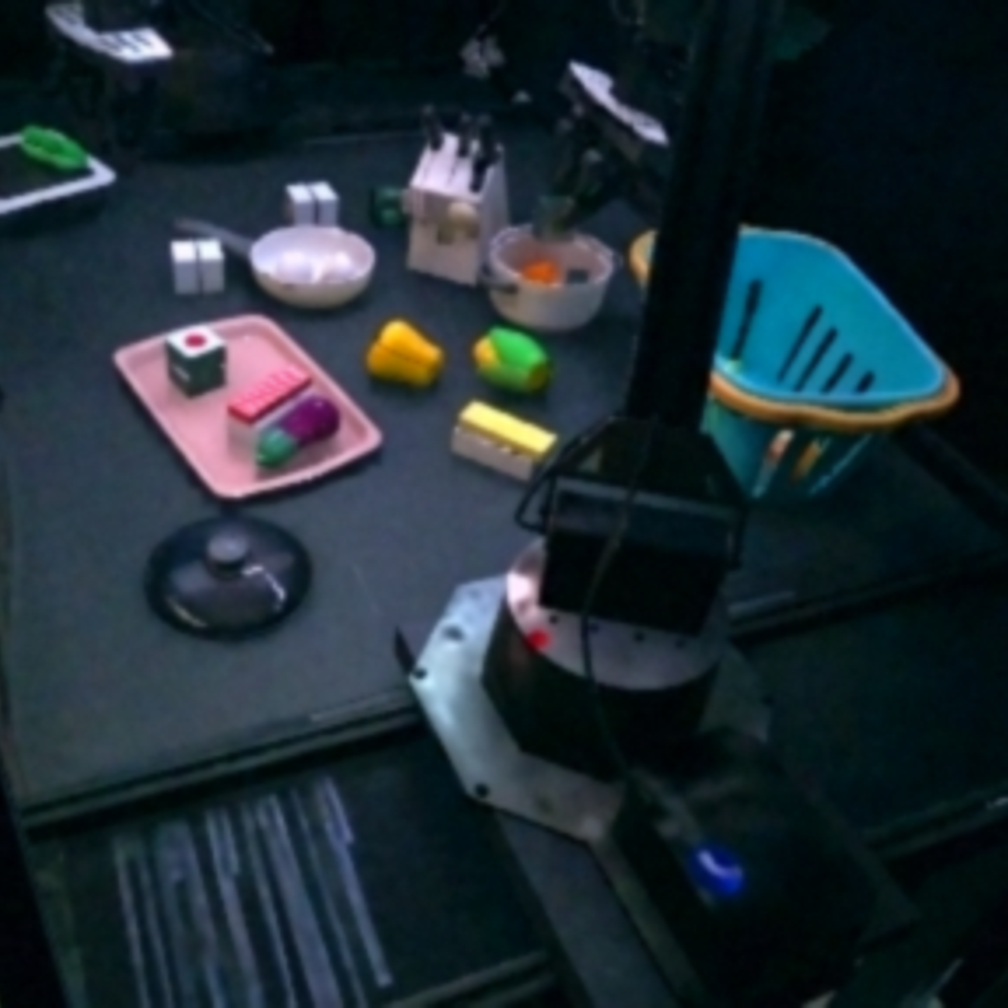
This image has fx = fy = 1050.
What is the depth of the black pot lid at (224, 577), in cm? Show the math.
Physical size ≈ 11.6 cm
Edge pixels: (144, 577), (314, 577)
Apparent size = 314 − 144 = 170 px
Depth = focal length × physical size / apparent size = 1050 × 11.6 / 170 = 71.6 cm
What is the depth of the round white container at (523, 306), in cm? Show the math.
Physical size ≈ 12.1 cm
Edge pixels: (494, 244), (598, 308)
Apparent size = √((598 − 494)² + (308 − 244)²) = 122 px
Depth = focal length × physical size / apparent size = 1050 × 12.1 / 122 = 104.1 cm
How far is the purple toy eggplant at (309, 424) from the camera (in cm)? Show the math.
Physical size ≈ 7.6 cm
Edge pixels: (264, 465), (334, 402)
Apparent size = √((334 − 264)² + (465 − 402)²) = 94 px
Depth = focal length × physical size / apparent size = 1050 × 7.6 / 94 = 84.9 cm
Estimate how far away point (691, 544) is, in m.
0.534
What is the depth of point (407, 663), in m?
0.655
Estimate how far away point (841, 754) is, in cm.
66.9
